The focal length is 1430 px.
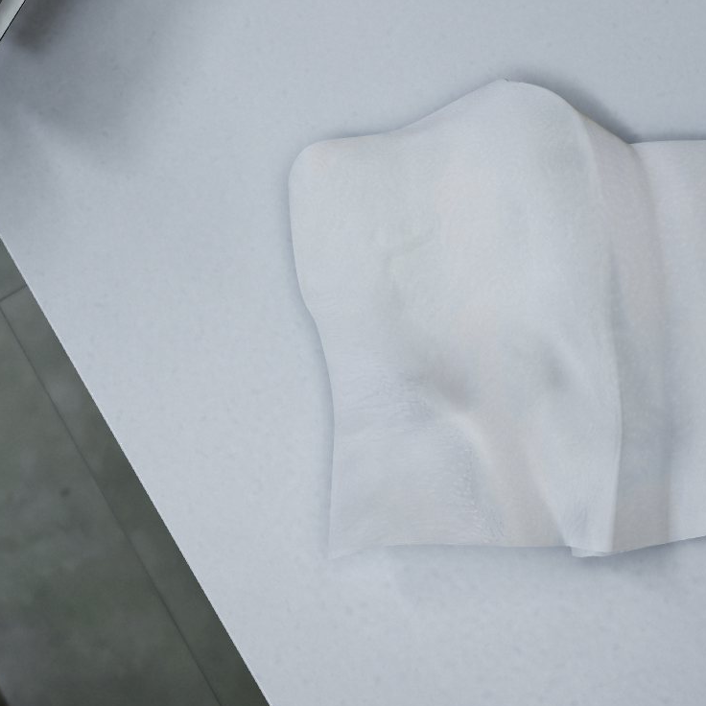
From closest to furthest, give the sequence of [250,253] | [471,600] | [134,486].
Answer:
[471,600], [250,253], [134,486]

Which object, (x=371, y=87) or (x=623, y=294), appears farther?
(x=371, y=87)

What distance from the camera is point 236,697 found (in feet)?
5.123

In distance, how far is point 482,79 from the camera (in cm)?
81.6

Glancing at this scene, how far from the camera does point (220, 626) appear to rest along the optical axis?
1.586 metres

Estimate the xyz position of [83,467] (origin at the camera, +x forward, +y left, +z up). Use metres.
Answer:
(1.652, 0.312, -0.133)

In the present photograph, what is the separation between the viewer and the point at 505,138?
2.543 feet

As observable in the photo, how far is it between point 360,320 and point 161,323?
0.111 metres

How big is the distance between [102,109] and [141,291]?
11.7cm

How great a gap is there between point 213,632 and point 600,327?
3.121ft

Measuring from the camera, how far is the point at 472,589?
28.71 inches

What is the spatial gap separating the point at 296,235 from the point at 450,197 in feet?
0.283

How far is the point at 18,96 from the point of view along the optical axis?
2.737 ft

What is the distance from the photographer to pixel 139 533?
1624 millimetres

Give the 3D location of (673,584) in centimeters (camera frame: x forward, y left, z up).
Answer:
(72.3, -16.0, -11.6)

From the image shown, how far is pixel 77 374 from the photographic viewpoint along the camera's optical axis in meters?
1.687

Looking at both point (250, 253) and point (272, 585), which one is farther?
point (250, 253)
